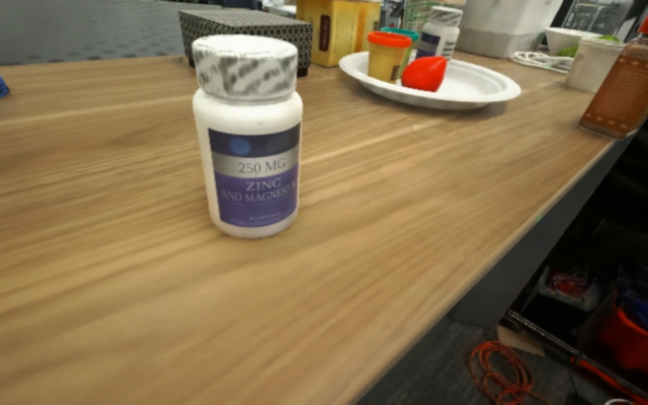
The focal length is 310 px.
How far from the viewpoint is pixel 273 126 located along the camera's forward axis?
0.396ft

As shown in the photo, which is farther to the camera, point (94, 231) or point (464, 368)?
point (464, 368)

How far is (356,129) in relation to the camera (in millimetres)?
275

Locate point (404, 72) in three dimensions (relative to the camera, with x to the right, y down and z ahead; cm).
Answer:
(8.7, -14.1, 33.7)

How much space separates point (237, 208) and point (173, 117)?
0.536 feet

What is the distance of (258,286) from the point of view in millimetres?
131

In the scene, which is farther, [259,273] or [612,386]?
[612,386]

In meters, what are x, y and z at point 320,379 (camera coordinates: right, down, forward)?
(-0.001, 0.059, 0.103)

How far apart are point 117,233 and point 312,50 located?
38.3cm

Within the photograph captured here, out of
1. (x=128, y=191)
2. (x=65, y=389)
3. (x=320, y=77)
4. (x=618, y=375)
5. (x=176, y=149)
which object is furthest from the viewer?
(x=618, y=375)

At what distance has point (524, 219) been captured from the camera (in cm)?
18.8

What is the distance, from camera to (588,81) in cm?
45.7

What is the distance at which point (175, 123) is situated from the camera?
0.25m

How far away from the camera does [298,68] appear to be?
377 millimetres

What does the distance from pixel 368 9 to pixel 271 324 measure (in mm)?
465

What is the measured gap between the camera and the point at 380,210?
0.18 m

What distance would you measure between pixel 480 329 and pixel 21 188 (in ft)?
4.96
